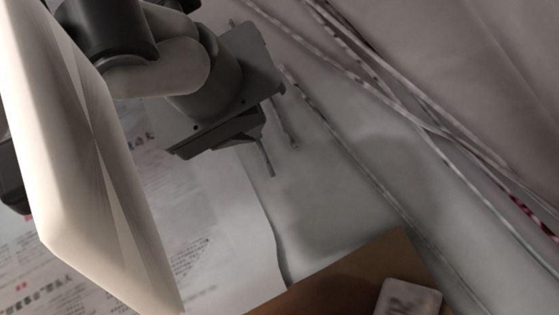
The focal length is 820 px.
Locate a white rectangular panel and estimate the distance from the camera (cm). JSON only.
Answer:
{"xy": [83, 201], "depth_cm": 21.8}

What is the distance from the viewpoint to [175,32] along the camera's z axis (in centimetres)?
54.9

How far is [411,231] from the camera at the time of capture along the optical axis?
65.6 cm

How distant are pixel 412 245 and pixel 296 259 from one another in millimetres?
96

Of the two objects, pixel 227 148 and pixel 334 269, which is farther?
pixel 227 148

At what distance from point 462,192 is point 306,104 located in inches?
6.22

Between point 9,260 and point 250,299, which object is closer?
point 250,299

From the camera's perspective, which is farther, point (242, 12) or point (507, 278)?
point (242, 12)

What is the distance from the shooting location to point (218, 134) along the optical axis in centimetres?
61.3

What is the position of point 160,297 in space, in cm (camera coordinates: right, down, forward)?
(-3.6, 4.3, 25.2)

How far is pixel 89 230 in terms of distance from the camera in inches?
8.32

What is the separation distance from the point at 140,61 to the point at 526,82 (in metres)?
0.342

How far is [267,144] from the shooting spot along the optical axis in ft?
2.354

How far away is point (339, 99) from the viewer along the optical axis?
2.361 ft

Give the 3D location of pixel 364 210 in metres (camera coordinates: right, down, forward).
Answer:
(0.069, 0.043, 0.672)

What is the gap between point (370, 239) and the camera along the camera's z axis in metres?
0.661

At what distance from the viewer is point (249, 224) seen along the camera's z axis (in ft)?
2.247

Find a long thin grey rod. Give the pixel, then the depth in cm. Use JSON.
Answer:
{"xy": [445, 261], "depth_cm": 63.6}

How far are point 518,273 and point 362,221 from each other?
0.421 ft
